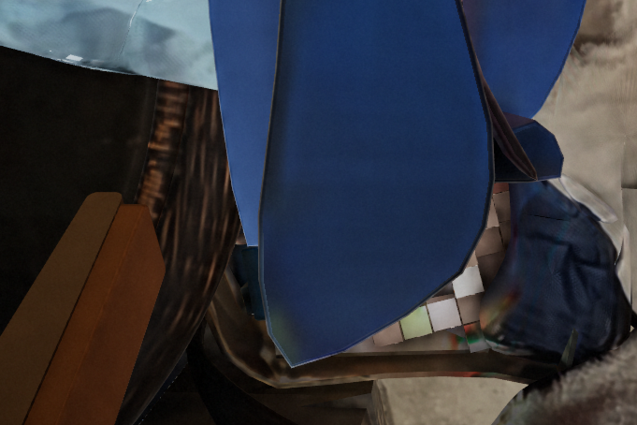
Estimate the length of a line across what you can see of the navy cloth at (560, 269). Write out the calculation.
Actual size ≈ 9.2 cm
Edges: (504, 257), (632, 286)
Size in the image = √((632 - 504)² + (286 - 257)²) = 131 px
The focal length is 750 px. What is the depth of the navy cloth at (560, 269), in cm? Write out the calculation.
Distance from the camera = focal length · actual size / size in the image = 750 · 9.2 / 131 = 52.7 cm
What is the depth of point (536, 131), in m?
0.109
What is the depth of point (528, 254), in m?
0.550
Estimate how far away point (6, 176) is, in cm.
42.4
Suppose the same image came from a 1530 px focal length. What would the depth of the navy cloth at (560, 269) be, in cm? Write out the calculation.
Distance from the camera = focal length · actual size / size in the image = 1530 · 9.2 / 131 = 107.5 cm
